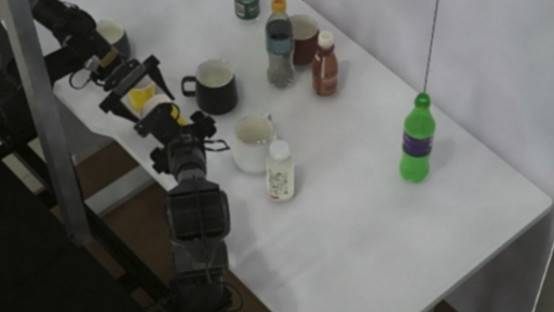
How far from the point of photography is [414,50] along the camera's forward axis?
241.2 cm

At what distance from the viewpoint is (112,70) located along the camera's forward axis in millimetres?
2139

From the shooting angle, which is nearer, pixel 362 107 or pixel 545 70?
pixel 545 70

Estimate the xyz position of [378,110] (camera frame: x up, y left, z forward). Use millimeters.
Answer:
(99, -221, 2454)

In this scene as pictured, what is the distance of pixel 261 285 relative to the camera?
7.165 feet

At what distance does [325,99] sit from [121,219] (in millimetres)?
908

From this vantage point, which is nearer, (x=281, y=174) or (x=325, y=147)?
(x=281, y=174)

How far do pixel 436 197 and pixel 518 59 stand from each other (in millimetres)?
342

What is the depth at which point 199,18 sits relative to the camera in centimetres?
263.9

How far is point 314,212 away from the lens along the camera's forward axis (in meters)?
2.289

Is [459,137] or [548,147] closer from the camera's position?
[548,147]

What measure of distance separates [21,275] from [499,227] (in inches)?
37.41

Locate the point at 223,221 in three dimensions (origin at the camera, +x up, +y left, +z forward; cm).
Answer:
(-10.1, 8.3, 173.8)

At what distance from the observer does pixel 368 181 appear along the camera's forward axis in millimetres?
2334

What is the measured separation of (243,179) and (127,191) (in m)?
0.898

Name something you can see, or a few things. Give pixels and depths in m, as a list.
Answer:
- cola bottle (280,37): 2.359 m
- black cup (211,98): 2.410 m
- brown coffee bottle (324,73): 2.418 m
- green soda bottle (414,157): 2.249 m
- white milk bottle (278,168): 2.221 m
- white cup (246,131): 2.370 m

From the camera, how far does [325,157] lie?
2.377 m

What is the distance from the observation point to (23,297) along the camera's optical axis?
2176 millimetres
